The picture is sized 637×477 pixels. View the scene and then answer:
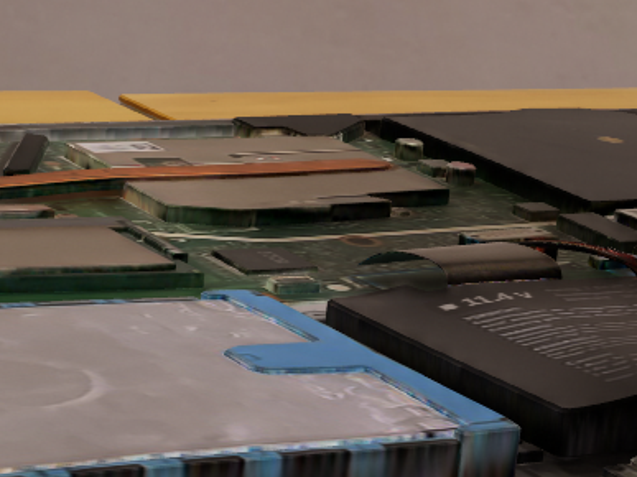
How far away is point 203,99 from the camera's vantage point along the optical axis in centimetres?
70.0

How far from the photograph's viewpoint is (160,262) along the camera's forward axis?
0.466 meters

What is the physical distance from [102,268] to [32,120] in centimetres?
19.8

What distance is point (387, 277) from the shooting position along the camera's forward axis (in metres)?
0.487

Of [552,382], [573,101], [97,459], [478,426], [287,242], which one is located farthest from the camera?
[573,101]

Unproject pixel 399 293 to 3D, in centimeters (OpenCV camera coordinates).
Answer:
(1.3, 0.9, 46.3)

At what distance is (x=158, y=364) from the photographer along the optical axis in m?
0.407

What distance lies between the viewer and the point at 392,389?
409 millimetres

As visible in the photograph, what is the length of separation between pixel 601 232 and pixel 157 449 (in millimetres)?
170

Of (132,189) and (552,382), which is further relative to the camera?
(132,189)

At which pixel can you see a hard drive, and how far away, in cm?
(203, 382), 40.1 cm

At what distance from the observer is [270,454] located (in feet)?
1.228

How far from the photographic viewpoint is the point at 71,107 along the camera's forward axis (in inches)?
26.49

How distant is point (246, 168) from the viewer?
543 millimetres

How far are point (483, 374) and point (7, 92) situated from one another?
0.283m

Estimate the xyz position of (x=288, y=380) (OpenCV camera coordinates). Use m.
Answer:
(-0.004, 0.020, 0.407)

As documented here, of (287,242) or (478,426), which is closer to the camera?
(478,426)

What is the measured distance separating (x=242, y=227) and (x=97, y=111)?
0.545 feet
